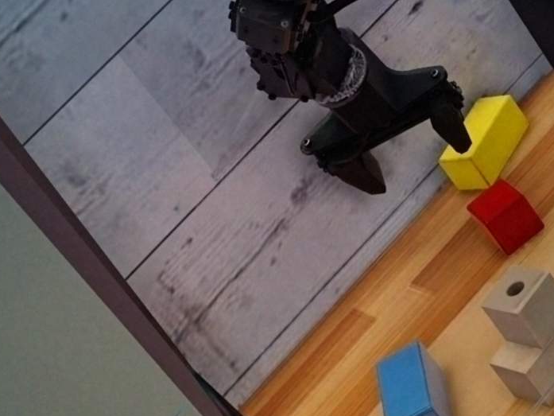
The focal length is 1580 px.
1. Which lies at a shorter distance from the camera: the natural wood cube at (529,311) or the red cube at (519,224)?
the natural wood cube
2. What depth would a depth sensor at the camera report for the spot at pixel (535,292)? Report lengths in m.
0.815m
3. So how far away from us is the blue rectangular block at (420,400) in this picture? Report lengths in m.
0.852m
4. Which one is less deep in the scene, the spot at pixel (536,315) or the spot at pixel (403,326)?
the spot at pixel (536,315)
